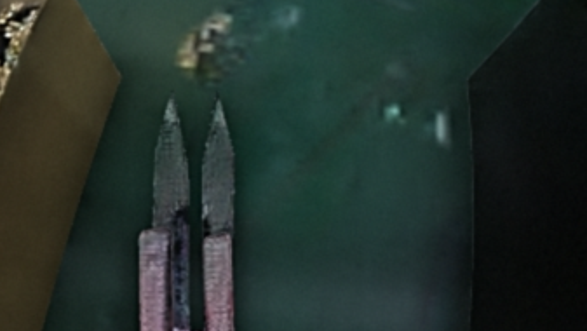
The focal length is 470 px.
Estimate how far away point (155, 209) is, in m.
0.110
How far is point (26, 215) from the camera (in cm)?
9.0
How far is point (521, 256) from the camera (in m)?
0.079
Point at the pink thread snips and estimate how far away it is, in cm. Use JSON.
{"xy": [162, 290], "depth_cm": 10.0}
